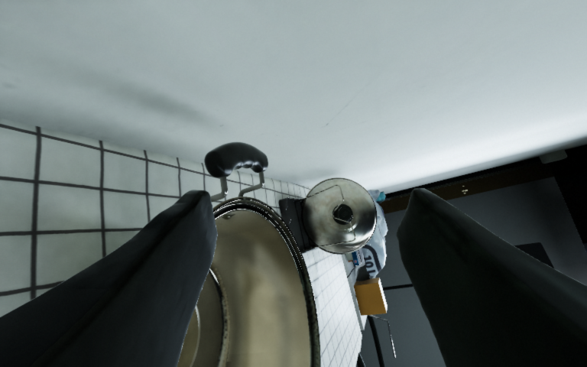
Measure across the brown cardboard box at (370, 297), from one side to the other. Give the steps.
Real size ≈ 11.6 cm
Edges: (356, 301), (383, 294)
Size in pixels = √((383 - 356)² + (301 - 294)²) = 28 px
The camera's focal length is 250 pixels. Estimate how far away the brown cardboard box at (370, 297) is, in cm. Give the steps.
Depth = focal length · real size / size in pixels = 250 · 11.6 / 28 = 103.6 cm
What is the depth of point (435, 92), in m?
0.320
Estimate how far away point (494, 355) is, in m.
0.048
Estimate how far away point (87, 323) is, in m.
0.037
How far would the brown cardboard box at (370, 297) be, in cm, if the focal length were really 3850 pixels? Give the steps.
Depth = focal length · real size / size in pixels = 3850 · 11.6 / 28 = 1595.0 cm
